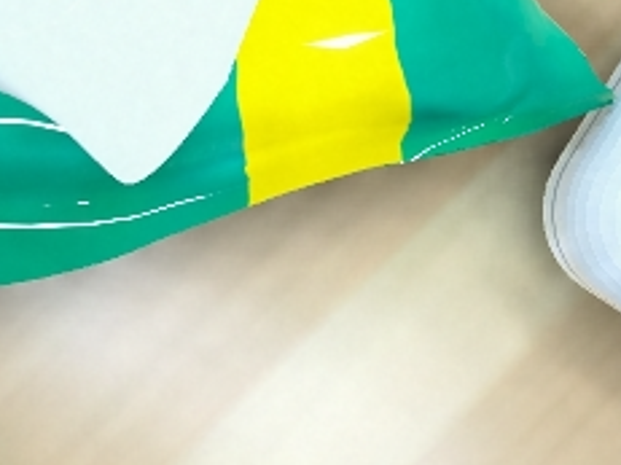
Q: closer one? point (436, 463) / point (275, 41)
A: Measured from the camera, the closer of point (436, 463) and point (275, 41) is point (275, 41).
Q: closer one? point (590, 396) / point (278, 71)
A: Measured from the camera, the closer of point (590, 396) and point (278, 71) is point (278, 71).
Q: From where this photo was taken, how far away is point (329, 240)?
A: Point (329, 240) appears at a camera distance of 274 mm.
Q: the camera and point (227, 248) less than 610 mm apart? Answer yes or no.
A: yes
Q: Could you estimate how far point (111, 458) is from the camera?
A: Point (111, 458) is at a depth of 271 mm.
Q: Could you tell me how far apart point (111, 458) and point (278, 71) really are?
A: The distance separating point (111, 458) and point (278, 71) is roughly 71 mm.
